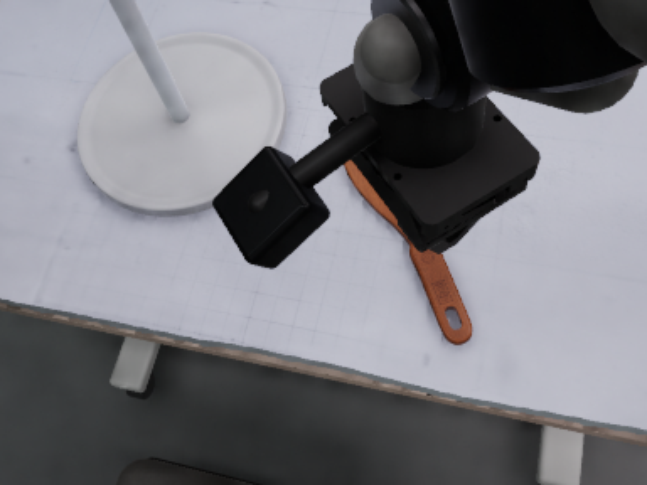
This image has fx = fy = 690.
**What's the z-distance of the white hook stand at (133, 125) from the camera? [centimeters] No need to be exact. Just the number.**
68

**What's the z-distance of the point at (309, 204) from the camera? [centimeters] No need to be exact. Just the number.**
31

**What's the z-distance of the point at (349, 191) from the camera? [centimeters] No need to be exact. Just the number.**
63

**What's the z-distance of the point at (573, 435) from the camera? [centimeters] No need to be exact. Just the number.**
105

